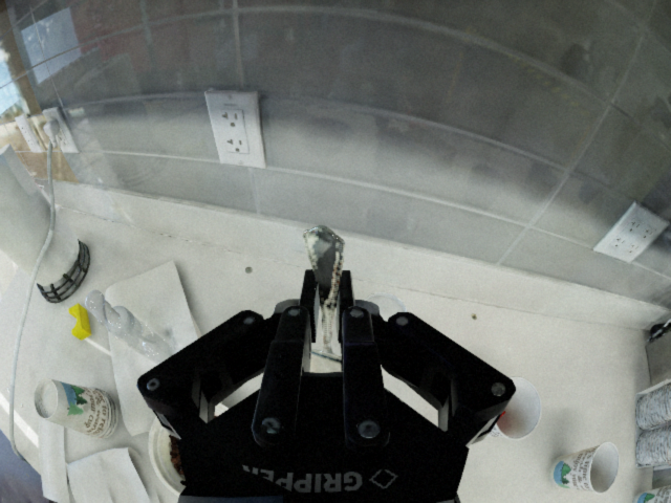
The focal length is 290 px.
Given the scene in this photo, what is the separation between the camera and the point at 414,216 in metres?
0.394

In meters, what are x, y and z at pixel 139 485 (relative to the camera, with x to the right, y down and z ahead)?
(-0.295, 0.353, 0.265)

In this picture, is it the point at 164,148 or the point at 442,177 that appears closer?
the point at 442,177

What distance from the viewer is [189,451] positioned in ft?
0.200

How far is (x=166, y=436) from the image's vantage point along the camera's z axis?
1.006 feet

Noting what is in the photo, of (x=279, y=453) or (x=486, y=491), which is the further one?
(x=486, y=491)

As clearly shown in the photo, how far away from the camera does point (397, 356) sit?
0.114 metres

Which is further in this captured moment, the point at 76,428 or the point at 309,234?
the point at 76,428

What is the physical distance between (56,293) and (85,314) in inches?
4.37

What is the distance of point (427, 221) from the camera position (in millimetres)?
396

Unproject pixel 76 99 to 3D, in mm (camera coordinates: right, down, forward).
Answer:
(-441, -260, 305)

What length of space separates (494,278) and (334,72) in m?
0.404

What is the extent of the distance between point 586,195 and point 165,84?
1.870ft

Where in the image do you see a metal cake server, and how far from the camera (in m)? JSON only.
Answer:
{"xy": [325, 245], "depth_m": 0.124}

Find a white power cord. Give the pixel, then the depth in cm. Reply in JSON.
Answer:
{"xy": [55, 126], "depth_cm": 33.4}

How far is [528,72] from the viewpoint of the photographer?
20.0cm

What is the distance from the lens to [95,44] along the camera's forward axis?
0.754 ft

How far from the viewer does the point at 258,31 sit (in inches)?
8.97

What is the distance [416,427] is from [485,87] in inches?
11.49
